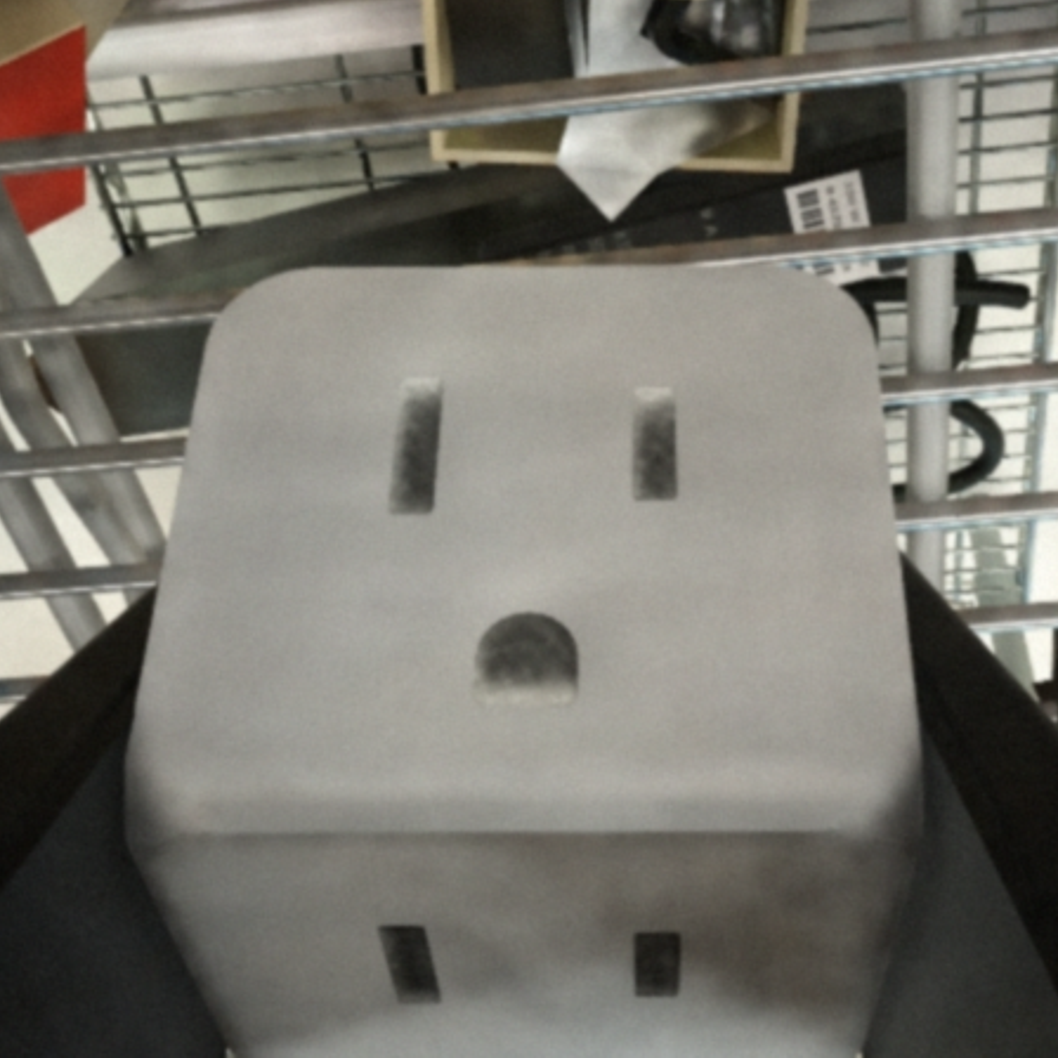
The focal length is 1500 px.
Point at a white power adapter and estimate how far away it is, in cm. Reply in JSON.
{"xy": [440, 652], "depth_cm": 7.3}
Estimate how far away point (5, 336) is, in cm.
16.5
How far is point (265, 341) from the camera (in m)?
0.084
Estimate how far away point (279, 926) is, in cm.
7.4
